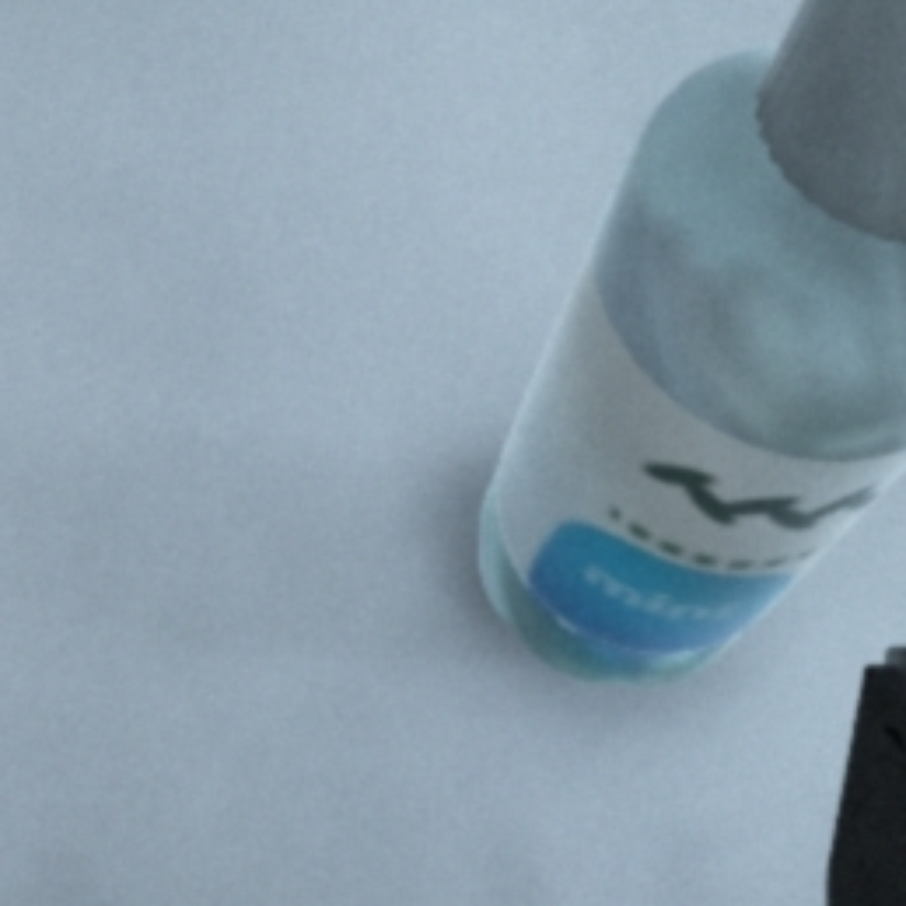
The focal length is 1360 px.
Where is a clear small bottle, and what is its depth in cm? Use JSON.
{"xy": [631, 529], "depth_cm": 15.4}
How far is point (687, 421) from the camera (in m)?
0.133
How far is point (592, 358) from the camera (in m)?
0.143
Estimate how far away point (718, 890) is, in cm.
17.7
